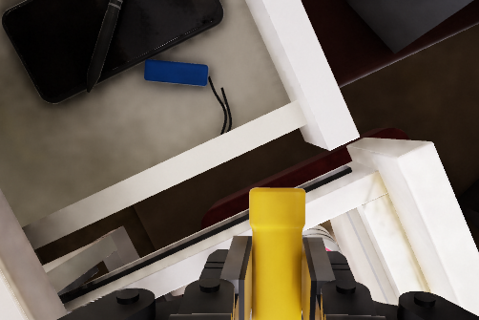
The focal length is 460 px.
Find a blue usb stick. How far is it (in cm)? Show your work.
Position in the image: (165, 68)
Edge pixels: (144, 69), (208, 75)
Size in the image = √((208 − 144)² + (75 − 69)²) = 64 px
Physical size ≈ 5.0 cm
Distance from the camera = focal length × physical size / size in the image = 460 × 5.0 / 64 = 35.9 cm
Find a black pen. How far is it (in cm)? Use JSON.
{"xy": [111, 20], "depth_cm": 34.4}
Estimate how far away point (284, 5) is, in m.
0.22
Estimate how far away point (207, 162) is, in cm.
29.0
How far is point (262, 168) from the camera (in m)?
0.93
